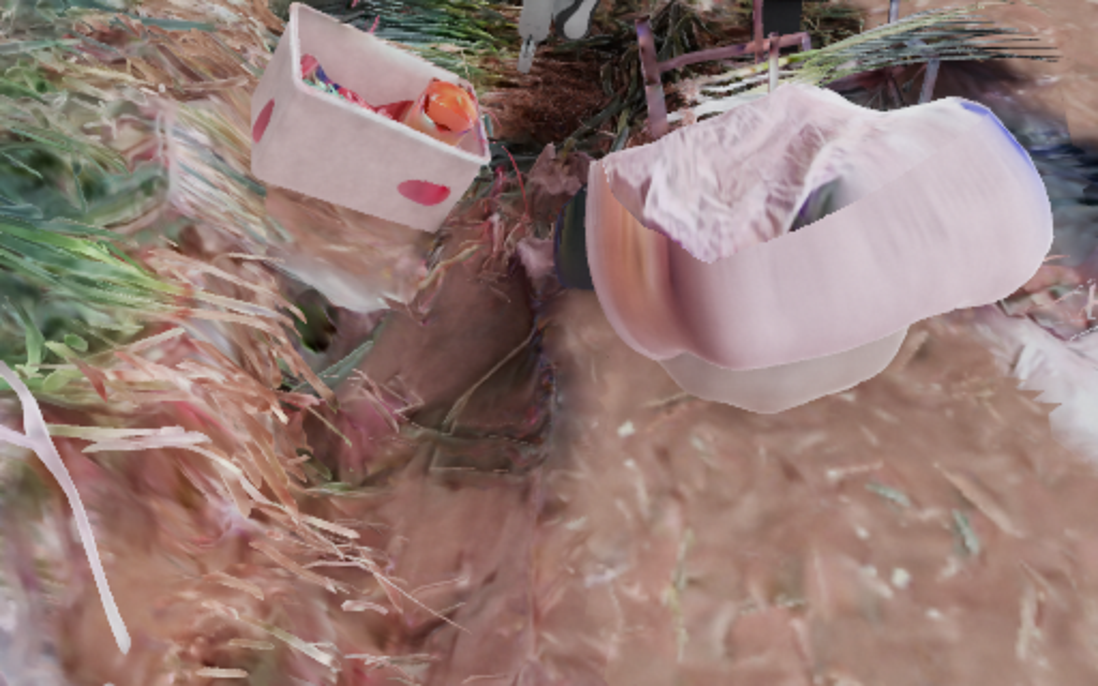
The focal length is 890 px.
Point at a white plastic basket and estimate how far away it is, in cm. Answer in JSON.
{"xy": [342, 140], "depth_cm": 210.7}
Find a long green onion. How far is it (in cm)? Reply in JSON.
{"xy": [972, 31], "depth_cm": 216.8}
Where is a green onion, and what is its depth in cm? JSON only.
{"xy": [858, 37], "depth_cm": 228.9}
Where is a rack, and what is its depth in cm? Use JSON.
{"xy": [655, 121], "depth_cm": 224.3}
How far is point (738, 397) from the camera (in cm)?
183.8
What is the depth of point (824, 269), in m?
1.60
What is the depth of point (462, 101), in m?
2.25
